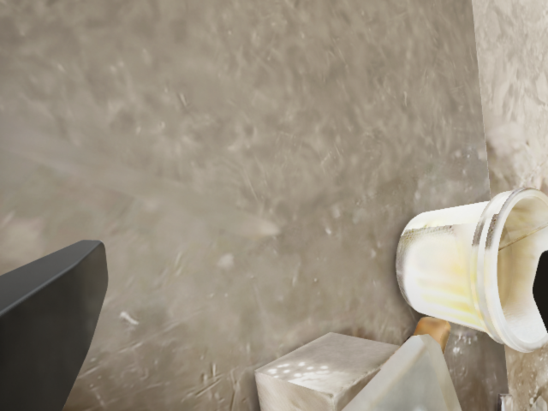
Input: I'm wondering how far the point at <220, 50> is from the point at <280, 205>. (Unit: mm) Just the number.
Output: 100
Input: Along the viewing direction, how far away is the point at <271, 29>? (Unit: mm) Just the number.
Output: 347
Input: Work out how far the point at <94, 316> is from the camera's viewpoint. (Unit: mm) Just the number.
Output: 105
Input: How far apart are the point at <199, 154> and the point at <233, 129> in real space, point to point? (Unit: mm) Just the number.
Output: 28
Input: Give the depth of the point at <199, 154> relative to the camera. (Unit: mm) Just the number.
Output: 310
Input: Between the point at <94, 316> and the point at <271, 29>, what's the distance? (Unit: mm) Just the number.
Output: 276
Input: depth of the point at <280, 205>
(Unit: mm) Just the number.
Output: 347
